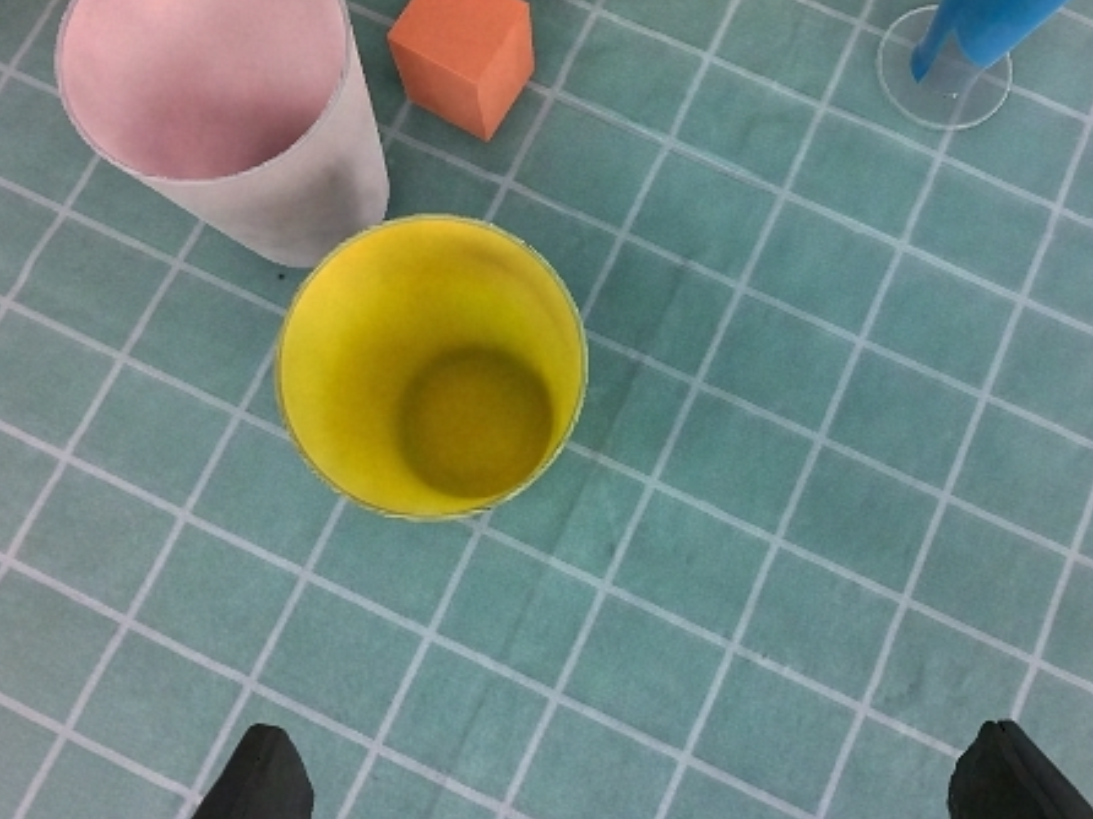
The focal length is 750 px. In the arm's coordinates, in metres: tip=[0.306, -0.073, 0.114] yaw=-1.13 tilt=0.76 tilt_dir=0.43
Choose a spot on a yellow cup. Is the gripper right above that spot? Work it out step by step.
Yellow cup: at (427, 400)
Where the gripper would land: (604, 652)
Error right in the picture ≈ -0.061 m
Error up in the picture ≈ 0.085 m
Picture right, in the arm's axes = (cos(yaw), sin(yaw)) = (cos(-1.13), sin(-1.13)) = (0.427, -0.904)
Picture up, in the arm's axes = (-sin(yaw), cos(yaw)) = (0.904, 0.427)
Move = error right × picture right + error up × picture up = -0.061 × (0.427, -0.904) + 0.085 × (0.904, 0.427) = (0.051, 0.091) m
Goal = tip + move = (0.306, -0.073) + (0.051, 0.091) = (0.357, 0.018) m
Distance to move = √(0.051² + 0.091²) = 0.104 m
Lined up (within 0.02 m)? 0.104 ≥ 0.02, so no
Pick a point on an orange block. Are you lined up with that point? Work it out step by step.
Orange block: at (466, 47)
Where the gripper would land: (604, 652)
Error right in the picture ≈ -0.046 m
Error up in the picture ≈ 0.198 m
Picture right, in the arm's axes = (cos(yaw), sin(yaw)) = (cos(-1.13), sin(-1.13)) = (0.427, -0.904)
Picture up, in the arm's axes = (-sin(yaw), cos(yaw)) = (0.904, 0.427)
Move = error right × picture right + error up × picture up = -0.046 × (0.427, -0.904) + 0.198 × (0.904, 0.427) = (0.159, 0.126) m
Goal = tip + move = (0.306, -0.073) + (0.159, 0.126) = (0.465, 0.053) m
Distance to move = √(0.159² + 0.126²) = 0.203 m
Lined up (within 0.02 m)? 0.203 ≥ 0.02, so no
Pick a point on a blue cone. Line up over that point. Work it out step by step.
Blue cone: at (959, 84)
Where the gripper would land: (604, 652)
Error right in the picture ≈ 0.131 m
Error up in the picture ≈ 0.203 m
Picture right, in the arm's axes = (cos(yaw), sin(yaw)) = (cos(-1.13), sin(-1.13)) = (0.427, -0.904)
Picture up, in the arm's axes = (-sin(yaw), cos(yaw)) = (0.904, 0.427)
Move = error right × picture right + error up × picture up = 0.131 × (0.427, -0.904) + 0.203 × (0.904, 0.427) = (0.239, -0.032) m
Goal = tip + move = (0.306, -0.073) + (0.239, -0.032) = (0.545, -0.105) m
Distance to move = √(0.239² + (-0.032)²) = 0.241 m
Already lined up (within 0.02 m)? 0.241 ≥ 0.02, so no
